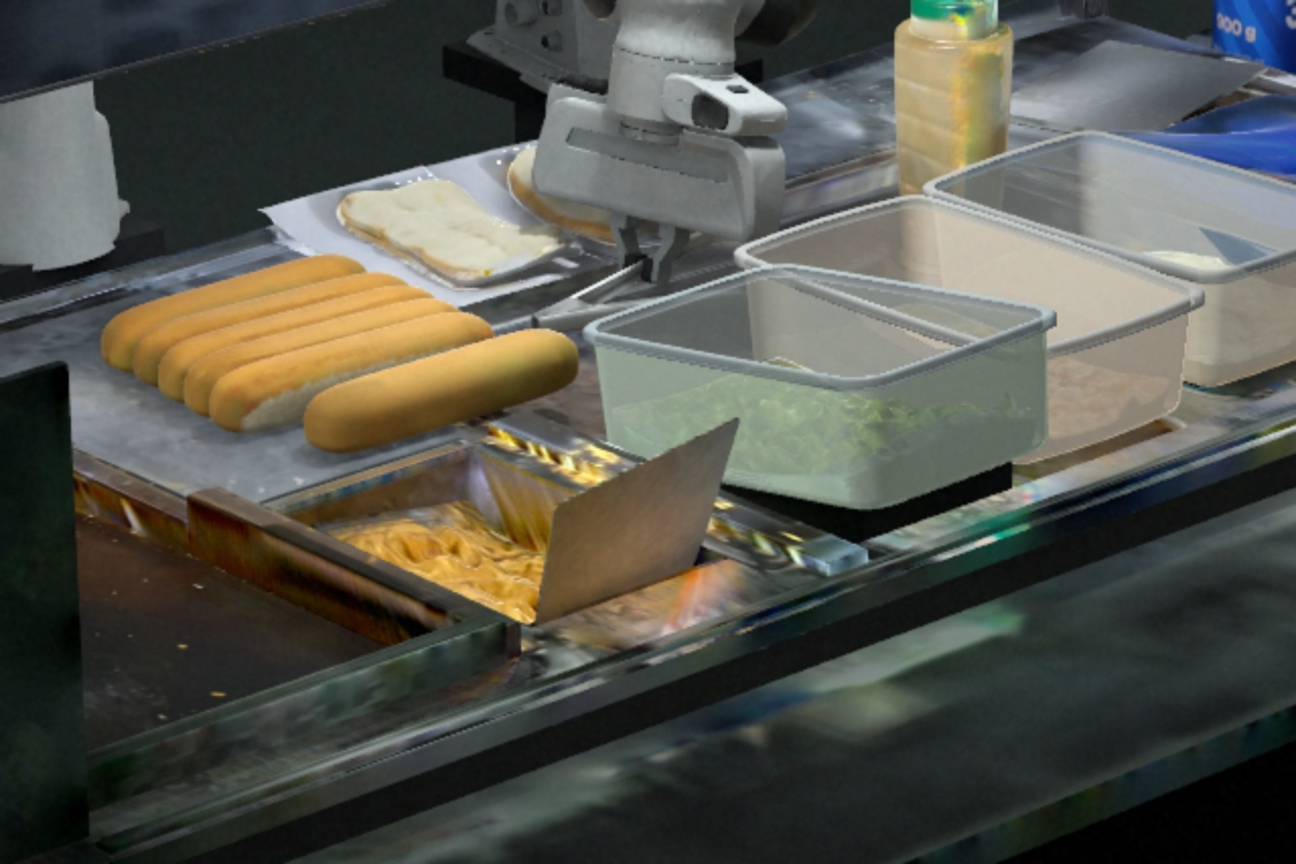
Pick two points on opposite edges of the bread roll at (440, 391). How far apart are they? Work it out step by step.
Actual size ≈ 5.0 cm
Endpoints: (430, 357), (450, 425)
Size in the image = √((450 - 430)² + (425 - 357)²) = 71 px
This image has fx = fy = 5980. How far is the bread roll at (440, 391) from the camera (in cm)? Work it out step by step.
Distance = focal length · actual size / size in the image = 5980 · 5.0 / 71 = 421.1 cm
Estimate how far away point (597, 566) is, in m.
3.817
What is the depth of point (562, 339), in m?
4.166
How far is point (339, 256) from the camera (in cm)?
431.5
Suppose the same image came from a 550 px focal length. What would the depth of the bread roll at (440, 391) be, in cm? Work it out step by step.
Distance = focal length · actual size / size in the image = 550 · 5.0 / 71 = 38.7 cm
